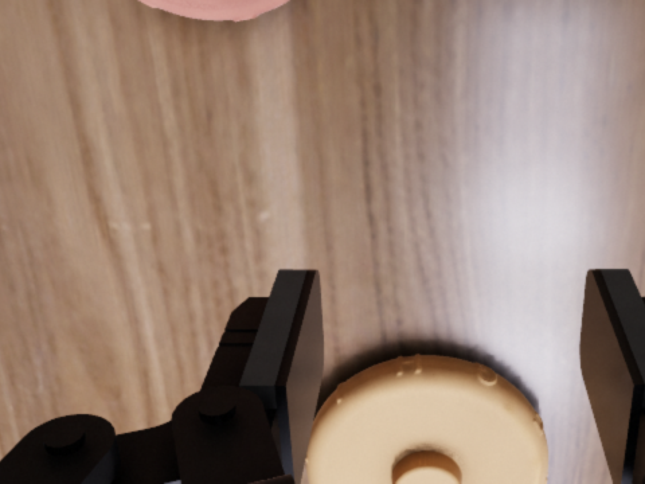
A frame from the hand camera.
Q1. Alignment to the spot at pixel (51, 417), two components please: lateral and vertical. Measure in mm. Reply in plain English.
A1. Before approaching the spot at pixel (51, 417), the arm must first move 151 mm left and 133 mm down.

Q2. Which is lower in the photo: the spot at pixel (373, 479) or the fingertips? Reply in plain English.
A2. The spot at pixel (373, 479) is lower in the photo.

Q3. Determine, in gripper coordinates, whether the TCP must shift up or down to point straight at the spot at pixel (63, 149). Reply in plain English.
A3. To aim directly at the spot at pixel (63, 149), the end effector must shift, in its own frame, down.

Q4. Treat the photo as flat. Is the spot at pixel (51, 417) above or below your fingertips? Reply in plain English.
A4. In the photo, the spot at pixel (51, 417) is below the fingertips.

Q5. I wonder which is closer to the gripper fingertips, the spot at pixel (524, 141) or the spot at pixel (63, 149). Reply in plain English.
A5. Between the spot at pixel (524, 141) and the spot at pixel (63, 149), the end effector is closest to the spot at pixel (524, 141).

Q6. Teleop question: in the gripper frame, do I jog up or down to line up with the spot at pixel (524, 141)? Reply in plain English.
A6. In the end effector's frame, the vertical direction toward the spot at pixel (524, 141) is down.

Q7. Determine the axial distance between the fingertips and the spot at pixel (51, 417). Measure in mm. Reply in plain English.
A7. Counting only the direction the gripper points, the spot at pixel (51, 417) is ahead of the jaw tips by 142 mm.

